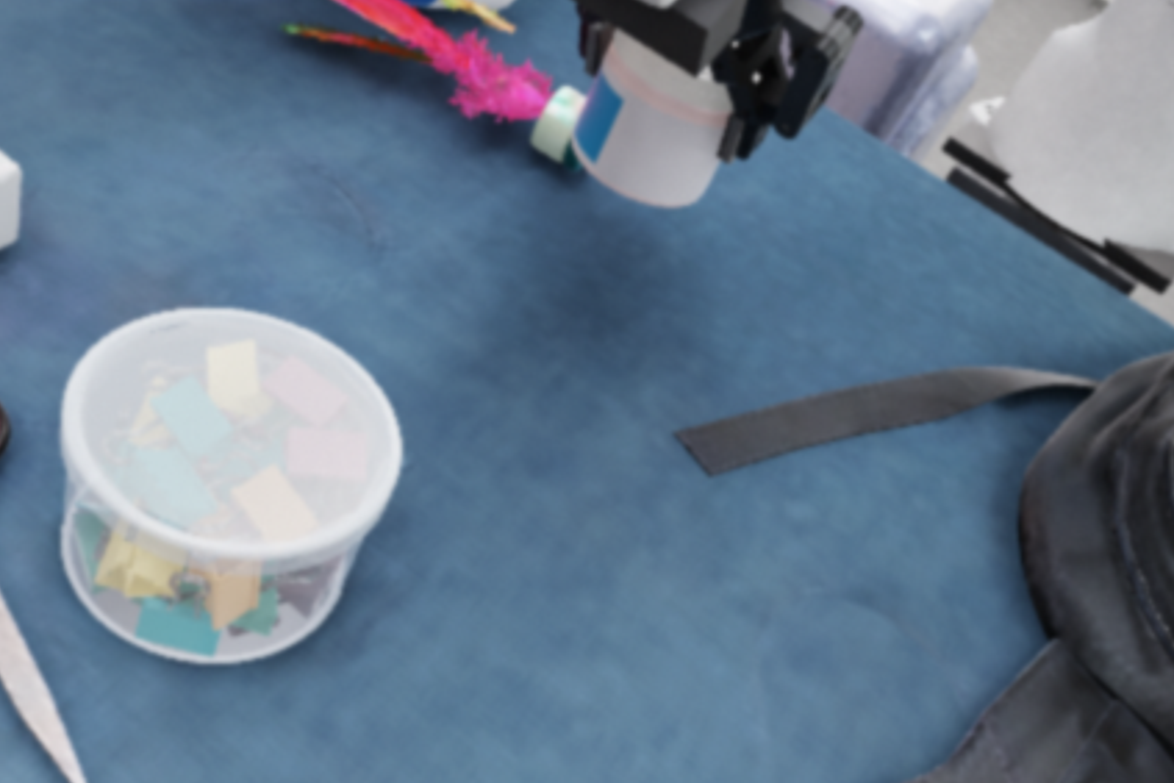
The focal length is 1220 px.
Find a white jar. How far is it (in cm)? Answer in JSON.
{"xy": [650, 162], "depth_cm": 55.0}
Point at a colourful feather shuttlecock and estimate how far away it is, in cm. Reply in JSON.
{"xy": [567, 112], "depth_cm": 62.7}
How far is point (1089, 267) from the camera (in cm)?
79.7
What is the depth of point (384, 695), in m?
0.394
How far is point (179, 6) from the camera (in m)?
0.639
